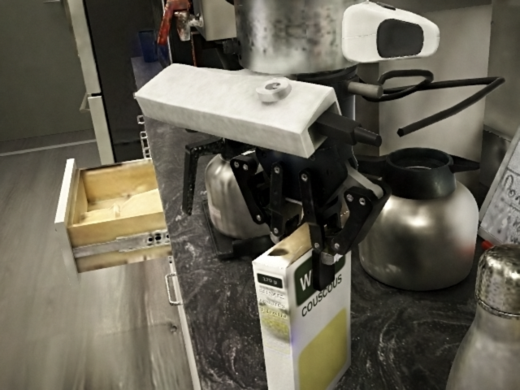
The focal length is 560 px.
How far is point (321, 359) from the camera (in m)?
0.488
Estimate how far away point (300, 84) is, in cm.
30.5
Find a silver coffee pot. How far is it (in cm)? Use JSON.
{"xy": [429, 217], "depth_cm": 71.7}
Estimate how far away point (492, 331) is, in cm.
35.1
